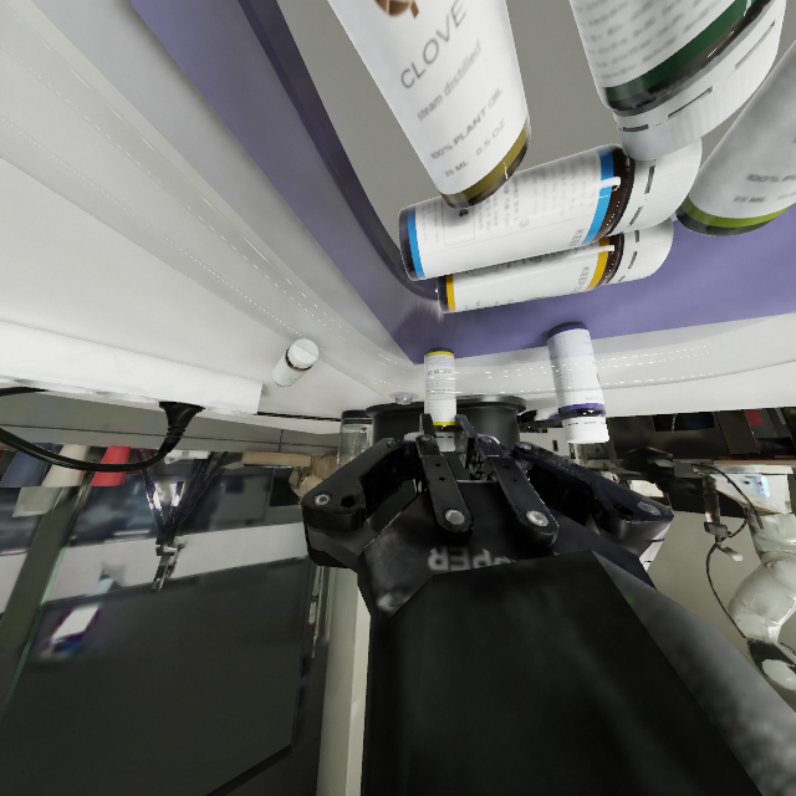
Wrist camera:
(1) With depth held fixed, what translation aligns the gripper with the white power strip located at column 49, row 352? Use metres.
Solution: left by 0.319 m; up by 0.050 m
(2) Project the fingertip-to-white power strip vector onto the approach axis: how long is it? Use metres.
Solution: about 0.027 m
